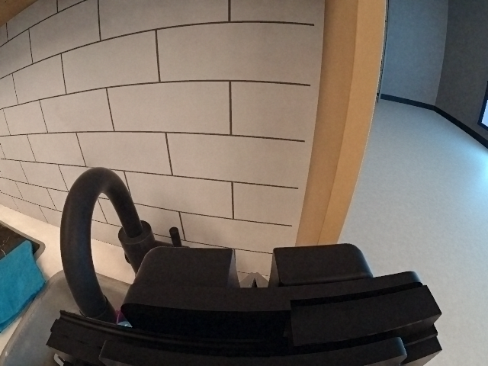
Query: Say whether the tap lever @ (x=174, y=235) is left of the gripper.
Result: Yes
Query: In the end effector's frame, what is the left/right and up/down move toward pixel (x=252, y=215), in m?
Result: 0.002 m to the left, 0.012 m up
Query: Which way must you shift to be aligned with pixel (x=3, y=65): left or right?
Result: Left
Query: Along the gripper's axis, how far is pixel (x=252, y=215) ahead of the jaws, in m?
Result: 0.055 m
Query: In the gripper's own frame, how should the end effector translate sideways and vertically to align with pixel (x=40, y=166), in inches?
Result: 10.1 in to the left, 1.6 in up
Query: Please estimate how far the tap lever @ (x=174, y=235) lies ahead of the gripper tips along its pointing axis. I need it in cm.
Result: 3.4 cm
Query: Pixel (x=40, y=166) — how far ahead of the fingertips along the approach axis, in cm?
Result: 9.3 cm
